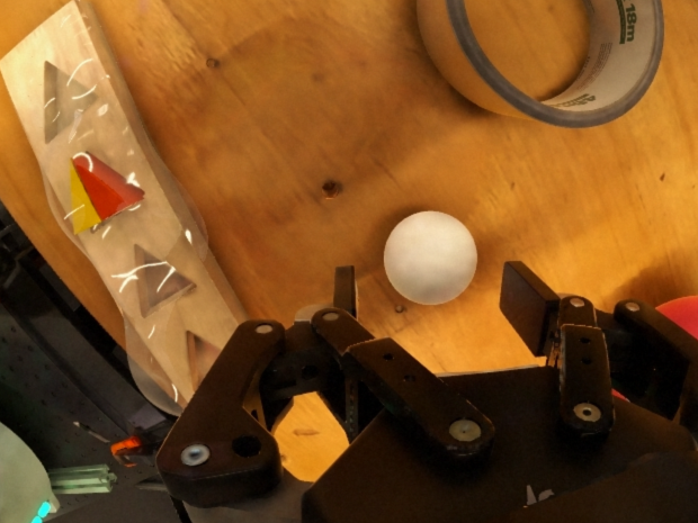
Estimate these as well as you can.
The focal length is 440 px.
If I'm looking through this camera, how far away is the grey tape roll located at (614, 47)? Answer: 14.6 cm.
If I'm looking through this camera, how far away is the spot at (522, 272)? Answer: 15.0 cm.
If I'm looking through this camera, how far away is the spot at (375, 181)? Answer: 19.1 cm.
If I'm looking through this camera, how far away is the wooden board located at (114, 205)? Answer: 16.1 cm.
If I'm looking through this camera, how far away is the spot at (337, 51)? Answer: 16.9 cm.
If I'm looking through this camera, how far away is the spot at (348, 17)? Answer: 16.3 cm.
